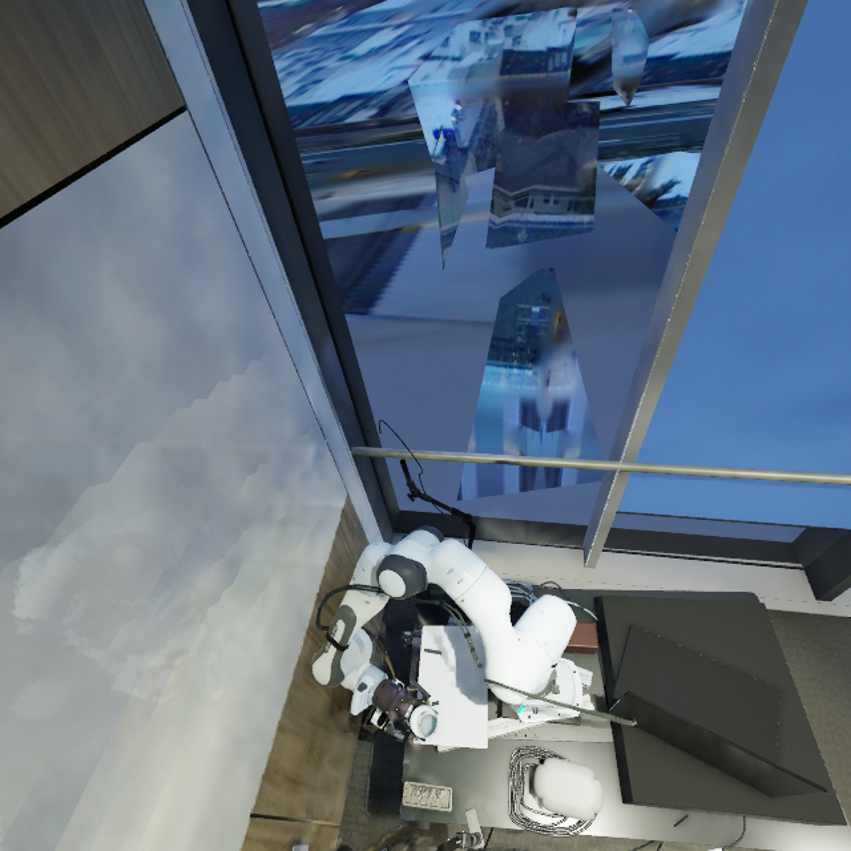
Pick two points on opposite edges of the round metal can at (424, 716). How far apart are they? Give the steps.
Physical size ≈ 8.9 cm
Edge pixels: (424, 704), (424, 737)
Size in pixels = 737 - 704 = 33 px
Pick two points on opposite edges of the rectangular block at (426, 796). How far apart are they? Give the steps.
Physical size ≈ 13.0 cm
Edge pixels: (402, 793), (453, 800)
Size in pixels = √((453 - 402)² + (800 - 793)²) = 51 px
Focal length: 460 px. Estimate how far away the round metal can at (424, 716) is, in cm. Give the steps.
Distance = focal length · physical size / size in pixels = 460 · 8.9 / 33 = 124.1 cm
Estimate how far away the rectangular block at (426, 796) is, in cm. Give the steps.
Distance = focal length · physical size / size in pixels = 460 · 13.0 / 51 = 117.3 cm
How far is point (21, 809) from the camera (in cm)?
57.8
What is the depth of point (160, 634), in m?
0.802
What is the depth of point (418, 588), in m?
1.029
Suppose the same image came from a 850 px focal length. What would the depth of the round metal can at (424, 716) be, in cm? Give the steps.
Distance = focal length · physical size / size in pixels = 850 · 8.9 / 33 = 229.2 cm
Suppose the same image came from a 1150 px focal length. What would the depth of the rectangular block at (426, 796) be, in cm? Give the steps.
Distance = focal length · physical size / size in pixels = 1150 · 13.0 / 51 = 293.1 cm
